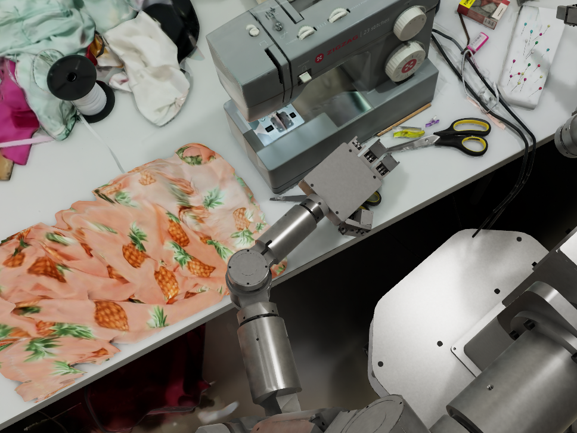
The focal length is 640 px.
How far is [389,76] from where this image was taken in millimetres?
1127

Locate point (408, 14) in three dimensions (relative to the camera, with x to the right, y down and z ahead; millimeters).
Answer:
(192, -323, 1014)

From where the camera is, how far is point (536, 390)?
607mm

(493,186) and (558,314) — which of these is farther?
(493,186)

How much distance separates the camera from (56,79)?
3.940 ft

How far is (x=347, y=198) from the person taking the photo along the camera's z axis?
1023mm

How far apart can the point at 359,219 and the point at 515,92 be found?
1.504ft

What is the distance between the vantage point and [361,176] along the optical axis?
40.96 inches

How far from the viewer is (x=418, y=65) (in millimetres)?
1144

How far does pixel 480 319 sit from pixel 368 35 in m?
0.761

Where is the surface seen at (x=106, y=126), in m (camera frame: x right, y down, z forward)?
(-0.363, -0.180, 1.283)

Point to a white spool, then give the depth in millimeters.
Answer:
(68, 80), 1198 millimeters

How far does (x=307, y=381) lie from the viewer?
6.026 feet

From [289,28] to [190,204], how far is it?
0.394 meters

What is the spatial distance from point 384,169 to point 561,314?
19.80 inches

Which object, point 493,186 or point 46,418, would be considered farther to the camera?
point 493,186

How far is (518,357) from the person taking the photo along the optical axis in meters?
0.634

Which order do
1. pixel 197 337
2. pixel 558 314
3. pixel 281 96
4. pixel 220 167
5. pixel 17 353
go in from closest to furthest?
pixel 558 314 → pixel 281 96 → pixel 17 353 → pixel 220 167 → pixel 197 337

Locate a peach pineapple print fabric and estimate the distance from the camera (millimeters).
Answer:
[101,256], 1174 millimeters
